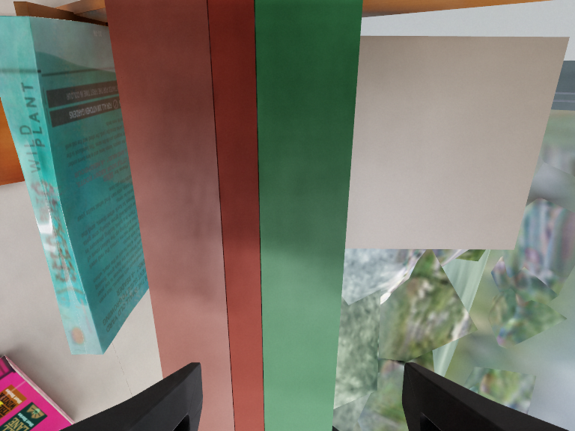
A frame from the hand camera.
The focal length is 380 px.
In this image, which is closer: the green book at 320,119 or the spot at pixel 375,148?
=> green book at 320,119
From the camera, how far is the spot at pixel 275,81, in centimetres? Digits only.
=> 10.6
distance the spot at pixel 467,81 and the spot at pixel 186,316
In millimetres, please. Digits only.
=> 244
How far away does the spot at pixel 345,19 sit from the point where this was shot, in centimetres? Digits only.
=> 10.0
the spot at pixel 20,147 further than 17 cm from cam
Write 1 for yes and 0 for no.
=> 1
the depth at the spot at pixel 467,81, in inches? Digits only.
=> 10.4
